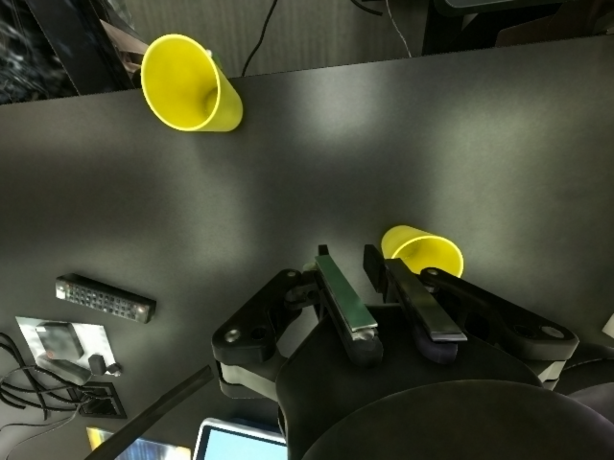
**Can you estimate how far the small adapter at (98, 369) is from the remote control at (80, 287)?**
8.1 in

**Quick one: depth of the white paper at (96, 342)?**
Roughly 16.6 in from the viewpoint.

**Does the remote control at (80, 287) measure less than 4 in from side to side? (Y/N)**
Y

